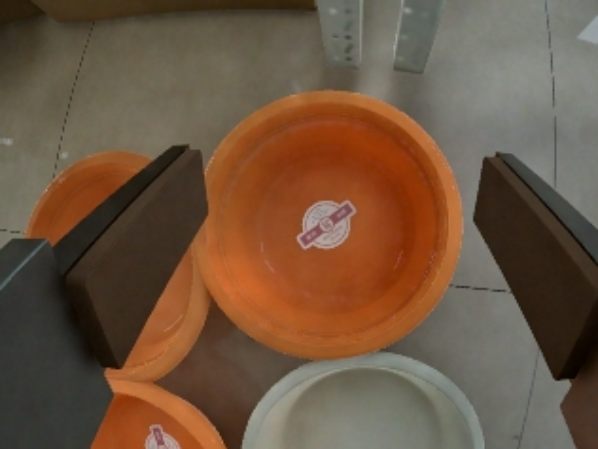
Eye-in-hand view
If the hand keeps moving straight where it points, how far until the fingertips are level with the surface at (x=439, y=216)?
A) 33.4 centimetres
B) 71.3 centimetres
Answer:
A
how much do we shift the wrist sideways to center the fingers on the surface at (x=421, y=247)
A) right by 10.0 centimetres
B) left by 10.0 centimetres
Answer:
A
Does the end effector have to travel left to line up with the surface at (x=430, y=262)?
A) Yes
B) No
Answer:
B
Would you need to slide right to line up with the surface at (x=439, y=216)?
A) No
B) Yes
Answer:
B
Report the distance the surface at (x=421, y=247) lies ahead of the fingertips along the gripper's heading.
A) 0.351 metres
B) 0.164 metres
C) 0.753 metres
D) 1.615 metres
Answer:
A
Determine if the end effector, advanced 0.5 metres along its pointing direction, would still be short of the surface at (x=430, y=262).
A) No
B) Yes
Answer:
A
